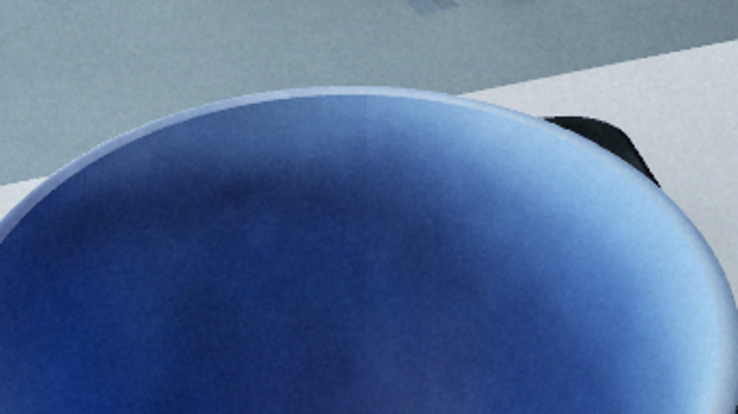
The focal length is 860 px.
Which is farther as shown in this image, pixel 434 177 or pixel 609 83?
pixel 609 83

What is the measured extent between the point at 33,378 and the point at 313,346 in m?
0.05

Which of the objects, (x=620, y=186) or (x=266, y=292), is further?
(x=266, y=292)

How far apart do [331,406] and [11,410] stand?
0.226 feet

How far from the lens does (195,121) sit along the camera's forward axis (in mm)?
119

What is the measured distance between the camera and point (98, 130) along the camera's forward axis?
187.5 cm

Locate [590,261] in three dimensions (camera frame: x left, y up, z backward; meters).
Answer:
(-0.030, -0.007, -0.116)

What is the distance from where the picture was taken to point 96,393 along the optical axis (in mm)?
116

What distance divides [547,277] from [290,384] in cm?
5.1

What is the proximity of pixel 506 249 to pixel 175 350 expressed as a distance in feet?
0.17

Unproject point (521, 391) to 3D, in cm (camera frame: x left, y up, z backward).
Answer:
(-2.4, -2.9, -13.4)

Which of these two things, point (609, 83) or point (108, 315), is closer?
point (108, 315)

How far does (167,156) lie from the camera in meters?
0.12

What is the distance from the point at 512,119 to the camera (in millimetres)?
119

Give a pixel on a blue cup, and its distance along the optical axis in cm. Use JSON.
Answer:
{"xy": [199, 277], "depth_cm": 13.0}

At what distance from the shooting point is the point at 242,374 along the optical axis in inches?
5.60

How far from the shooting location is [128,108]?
1.95 meters

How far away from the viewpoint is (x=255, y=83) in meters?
2.05
